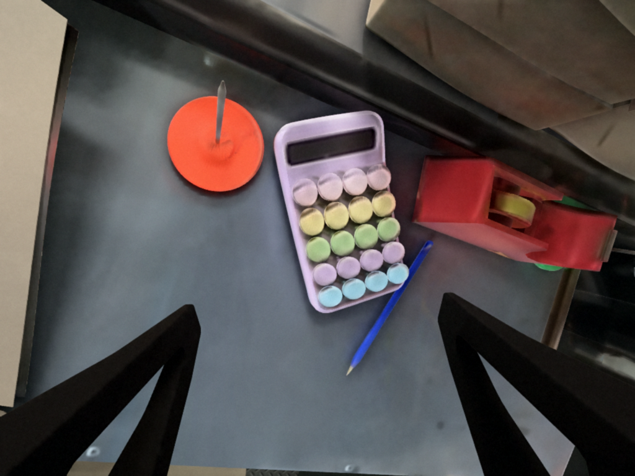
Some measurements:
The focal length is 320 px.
### Estimate depth: the red tape dispenser at <568, 234>.
26.7 cm

### Does the blue pen at <421, 257> lie farther from the camera than the surface at <20, 70>?
yes

### Give an estimate of the distance between the orange receipt spike at <230, 158> and the blue pen at <421, 257>.
18.3 cm

### Could you work out the distance between the lilac calculator at <355, 227> and the surface at <550, 85>?
15.9 cm

### Please report the distance between the lens and the orange receipt spike at <230, 158>.
22.6 cm

### How far into the scene is the lilac calculator at <355, 227>, counting from the camera?
25.2 cm

